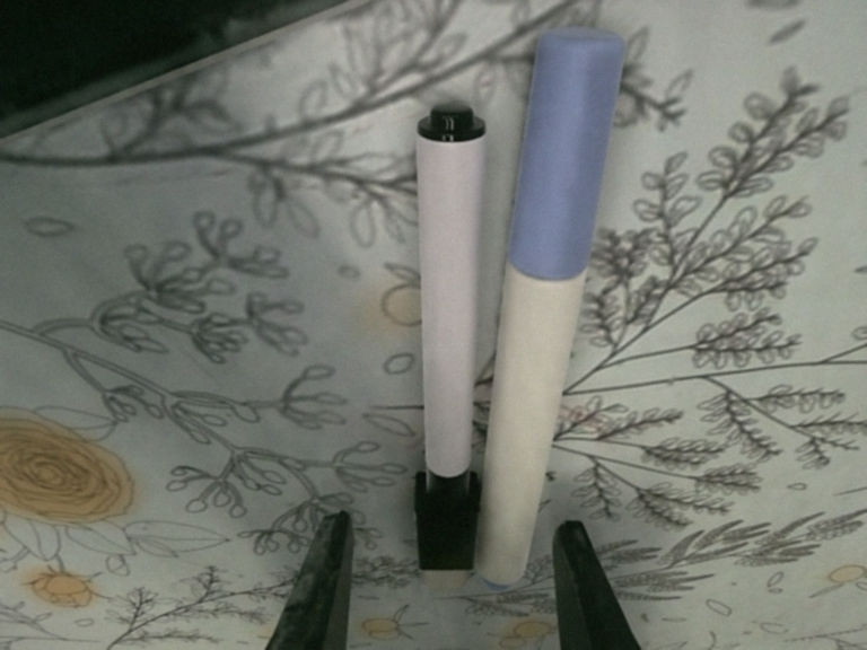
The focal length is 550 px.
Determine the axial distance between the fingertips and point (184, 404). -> 1.1 cm
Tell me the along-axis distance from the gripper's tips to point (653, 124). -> 0.5 cm
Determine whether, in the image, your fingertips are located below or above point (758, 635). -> above
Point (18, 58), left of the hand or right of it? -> left
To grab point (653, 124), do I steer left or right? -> right
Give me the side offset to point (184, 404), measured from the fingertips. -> 5.6 cm left
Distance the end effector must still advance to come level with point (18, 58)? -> 1.6 cm
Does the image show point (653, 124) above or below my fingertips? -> above
